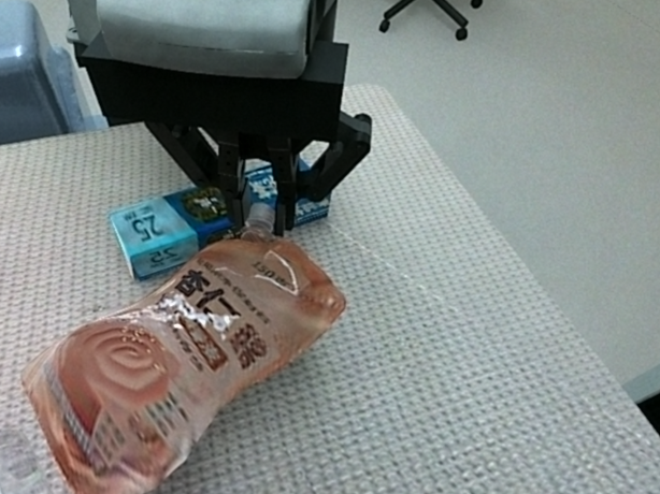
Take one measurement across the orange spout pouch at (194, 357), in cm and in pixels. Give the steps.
Physical span ~ 18.5 cm
Opposite edges: (50, 449), (326, 274)
Span in the image = sqrt((326 - 50)**2 + (449 - 274)**2) = 327 px
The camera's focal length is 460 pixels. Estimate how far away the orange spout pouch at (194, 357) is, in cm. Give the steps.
Depth = focal length * physical span / span in the image = 460 * 18.5 / 327 = 26.0 cm
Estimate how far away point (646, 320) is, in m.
1.293
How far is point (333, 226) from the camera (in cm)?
51.5
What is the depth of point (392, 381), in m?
0.409
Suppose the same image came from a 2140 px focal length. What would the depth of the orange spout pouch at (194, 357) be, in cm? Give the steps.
Depth = focal length * physical span / span in the image = 2140 * 18.5 / 327 = 121.1 cm
